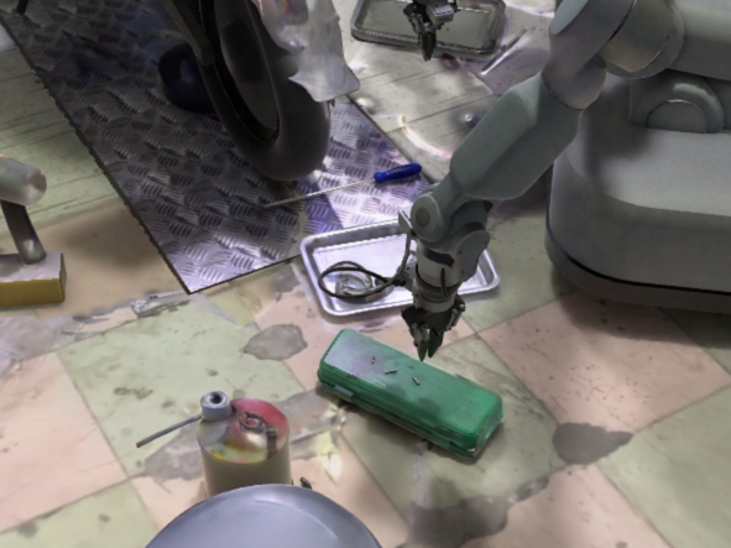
depth check: the green plastic case near (346, 372) beyond the oil can near (238, 450)?
yes
Which is nearer to the camera, would you say: the spot at pixel (264, 290) or the spot at pixel (355, 3)?
spot at pixel (264, 290)
Is the spot at pixel (617, 55) nearer the camera than the spot at pixel (239, 55) is?
yes
In this image, is the spot at pixel (259, 100) over 1 meter away from the camera?
yes
How far away does the spot at pixel (706, 307) sit from the point where this was shot, in metres? No need to be exact. Digits only.
2.2
